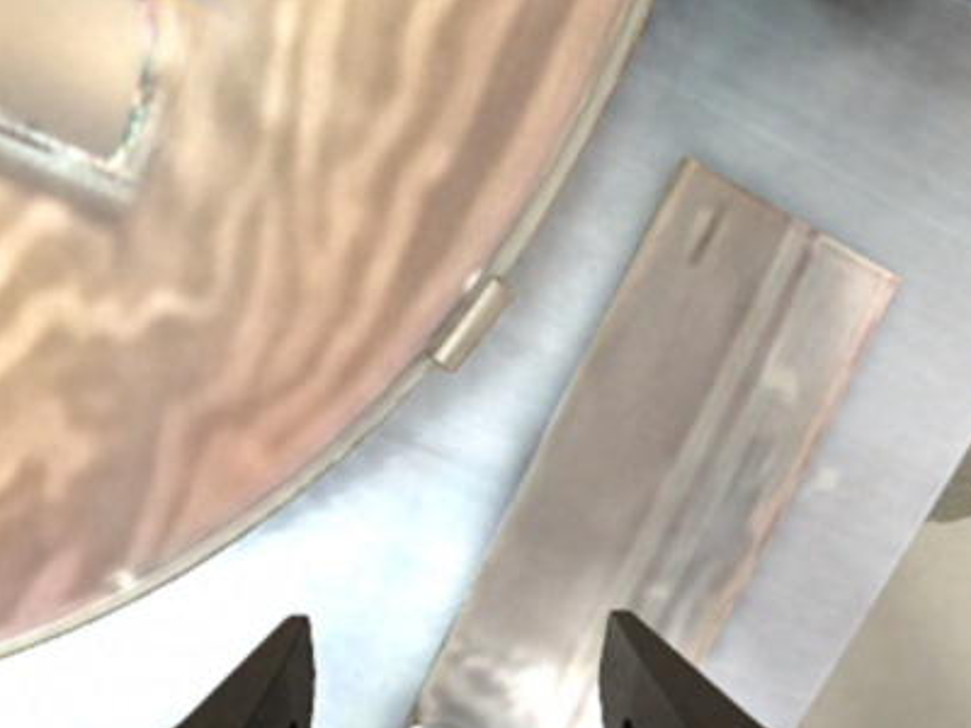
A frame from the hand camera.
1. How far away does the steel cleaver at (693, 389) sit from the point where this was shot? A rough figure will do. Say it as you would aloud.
Ten inches
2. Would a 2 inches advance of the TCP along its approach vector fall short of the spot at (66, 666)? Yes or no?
Yes
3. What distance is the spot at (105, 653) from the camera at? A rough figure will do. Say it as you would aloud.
Eleven inches
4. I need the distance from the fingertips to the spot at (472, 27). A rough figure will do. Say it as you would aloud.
Five inches
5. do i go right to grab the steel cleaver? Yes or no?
Yes
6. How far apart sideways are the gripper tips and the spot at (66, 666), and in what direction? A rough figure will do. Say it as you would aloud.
Left: five inches
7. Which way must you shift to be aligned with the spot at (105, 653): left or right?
Left
